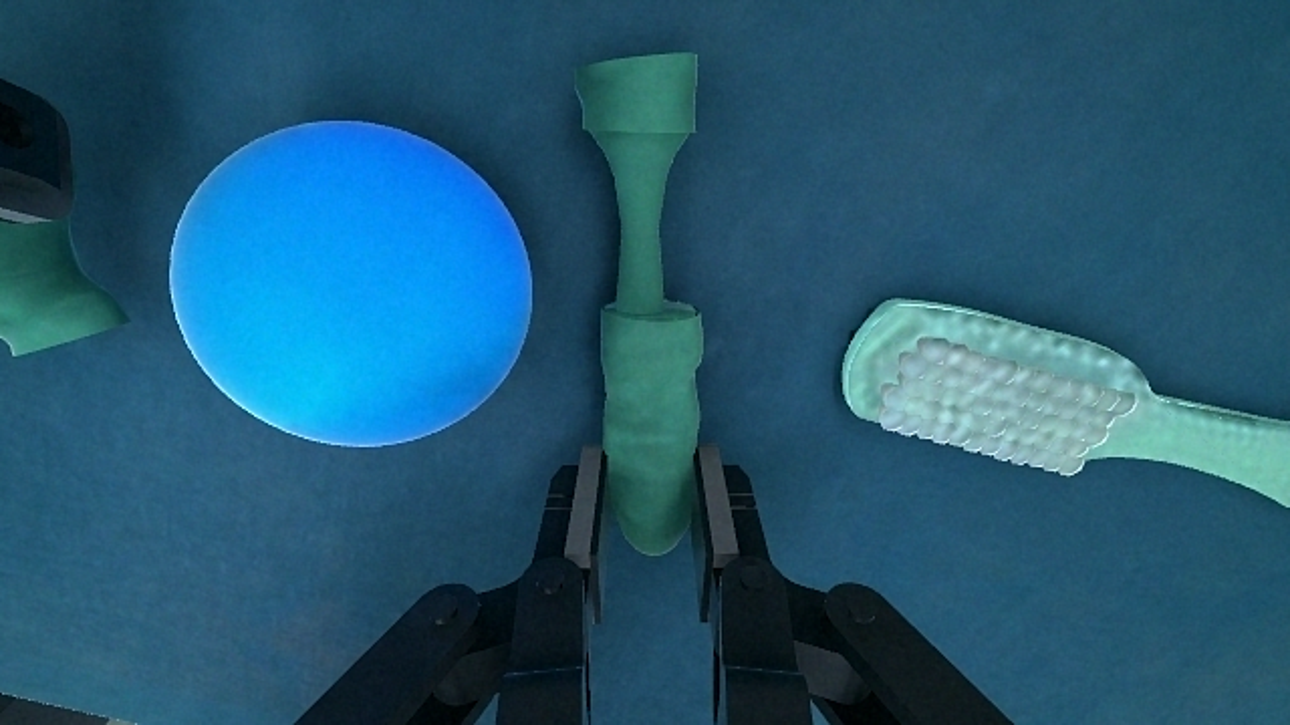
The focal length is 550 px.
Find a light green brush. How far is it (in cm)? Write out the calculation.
Position in the image: (1043, 395)
Endpoints: (1056, 471), (1090, 341)
Apparent size = sqrt((1090 - 1056)**2 + (471 - 341)**2) = 134 px
Real size ~ 3.4 cm
Depth = focal length * real size / apparent size = 550 * 3.4 / 134 = 14.0 cm
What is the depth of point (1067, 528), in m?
0.171
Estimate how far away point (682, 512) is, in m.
0.135
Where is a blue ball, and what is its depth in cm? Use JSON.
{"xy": [398, 278], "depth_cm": 8.4}
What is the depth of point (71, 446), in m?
0.163
